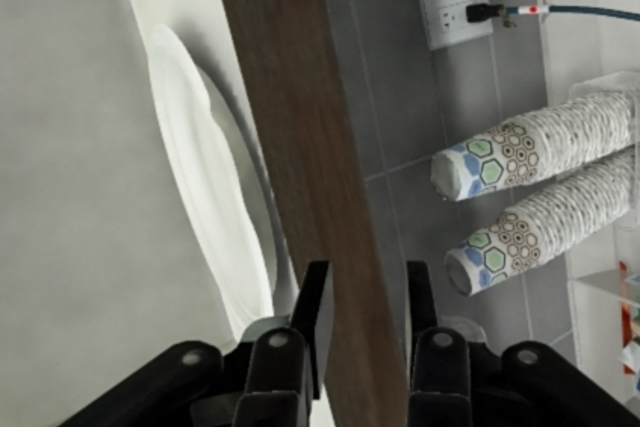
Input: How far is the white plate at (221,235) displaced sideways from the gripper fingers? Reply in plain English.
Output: The sideways correction needed to align the end effector with the white plate at (221,235) is 13.2 cm to the left.
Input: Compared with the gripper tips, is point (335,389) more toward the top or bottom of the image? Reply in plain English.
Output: Point (335,389) is closer to the bottom edge than the gripper tips.
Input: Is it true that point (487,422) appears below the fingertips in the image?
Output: Yes.
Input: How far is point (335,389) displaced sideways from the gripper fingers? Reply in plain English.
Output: The sideways correction needed to align the end effector with point (335,389) is 2.7 cm to the left.
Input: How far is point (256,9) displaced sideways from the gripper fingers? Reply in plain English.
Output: The sideways correction needed to align the end effector with point (256,9) is 6.3 cm to the left.
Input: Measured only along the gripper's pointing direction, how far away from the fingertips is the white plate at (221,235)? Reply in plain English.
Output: The white plate at (221,235) lies ahead of the gripper tips, along the gripper axis, by 26.2 cm.
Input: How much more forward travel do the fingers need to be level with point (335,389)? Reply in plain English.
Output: Along the gripper's pointing direction, point (335,389) lies ahead of the fingertips by 13.3 cm.
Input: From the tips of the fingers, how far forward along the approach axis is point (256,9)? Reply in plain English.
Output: Looking down the gripper's axis, the fingertips are behind point (256,9) by 14.3 cm.
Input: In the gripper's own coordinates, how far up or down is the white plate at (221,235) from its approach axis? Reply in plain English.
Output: The up/down move of the end effector in its own frame that lines it up with the white plate at (221,235) is 10.8 cm down.
